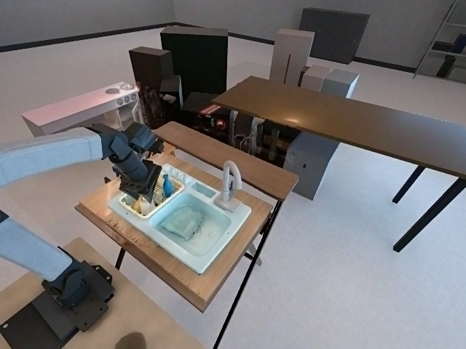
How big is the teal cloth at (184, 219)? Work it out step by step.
True span ≈ 10.0 cm
Opposite edges: (171, 233), (193, 211)
Span in the image = √((193 - 171)² + (233 - 211)²) = 31 px
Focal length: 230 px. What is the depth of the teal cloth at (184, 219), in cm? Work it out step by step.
Distance from the camera = focal length × true span / span in the image = 230 × 10.0 / 31 = 74.2 cm
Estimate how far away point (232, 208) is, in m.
0.723
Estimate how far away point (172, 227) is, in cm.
72.4
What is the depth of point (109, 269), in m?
0.676
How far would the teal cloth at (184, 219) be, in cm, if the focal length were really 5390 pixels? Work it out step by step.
Distance from the camera = focal length × true span / span in the image = 5390 × 10.0 / 31 = 1738.7 cm
